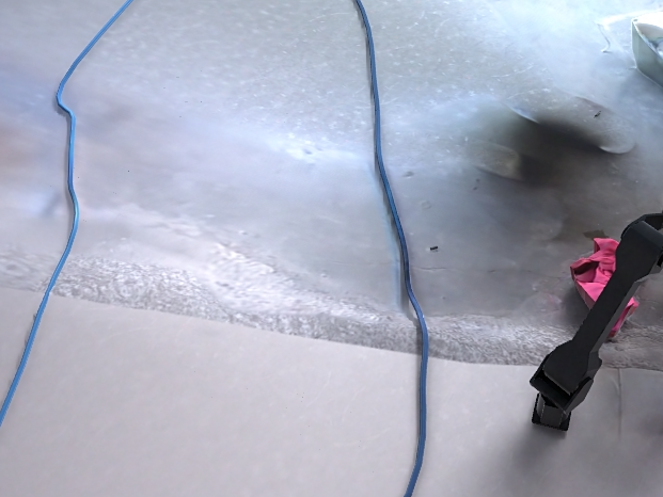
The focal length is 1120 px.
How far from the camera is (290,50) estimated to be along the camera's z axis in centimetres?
278.5

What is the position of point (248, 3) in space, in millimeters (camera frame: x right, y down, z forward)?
(-217, -638, 2918)

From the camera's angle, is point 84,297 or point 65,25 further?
point 65,25

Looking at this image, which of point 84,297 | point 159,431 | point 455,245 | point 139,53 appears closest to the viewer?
point 159,431

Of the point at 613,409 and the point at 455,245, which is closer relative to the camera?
the point at 613,409

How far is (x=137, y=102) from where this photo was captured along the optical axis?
104.61 inches

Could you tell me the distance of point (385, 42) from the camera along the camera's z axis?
2803 millimetres

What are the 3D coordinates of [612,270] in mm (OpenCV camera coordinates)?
(553, 43, 2211)

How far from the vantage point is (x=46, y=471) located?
193.6 centimetres

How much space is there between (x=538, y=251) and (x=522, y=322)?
19.7 cm

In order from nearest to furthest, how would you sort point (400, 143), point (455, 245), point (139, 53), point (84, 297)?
1. point (84, 297)
2. point (455, 245)
3. point (400, 143)
4. point (139, 53)

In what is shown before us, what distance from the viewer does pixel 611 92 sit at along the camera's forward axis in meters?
2.66

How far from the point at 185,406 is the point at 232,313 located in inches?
9.03

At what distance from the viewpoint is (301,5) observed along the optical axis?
2.91 m

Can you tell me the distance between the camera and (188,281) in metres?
2.26

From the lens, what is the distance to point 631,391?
203.0 cm

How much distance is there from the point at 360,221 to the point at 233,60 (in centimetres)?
63.0

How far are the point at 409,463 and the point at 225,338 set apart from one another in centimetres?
43.2

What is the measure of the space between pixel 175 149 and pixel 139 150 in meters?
0.08

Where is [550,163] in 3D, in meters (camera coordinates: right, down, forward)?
(0.489, -0.189, 2.504)

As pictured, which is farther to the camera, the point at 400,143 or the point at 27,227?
the point at 400,143

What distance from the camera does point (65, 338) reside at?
2.13 m

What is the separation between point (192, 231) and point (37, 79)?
0.66m
